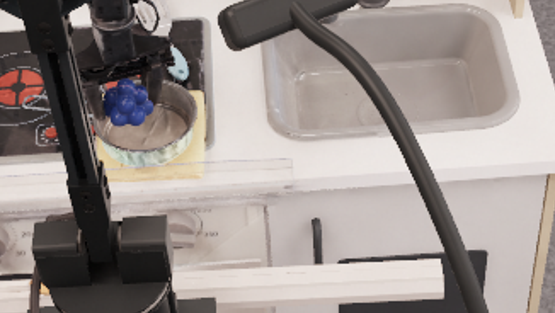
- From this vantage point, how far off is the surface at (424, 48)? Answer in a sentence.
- Its depth is about 140 centimetres.
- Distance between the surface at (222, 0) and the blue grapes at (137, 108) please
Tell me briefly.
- Somewhere around 25 centimetres.
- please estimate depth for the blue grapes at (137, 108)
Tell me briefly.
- Close to 119 centimetres.
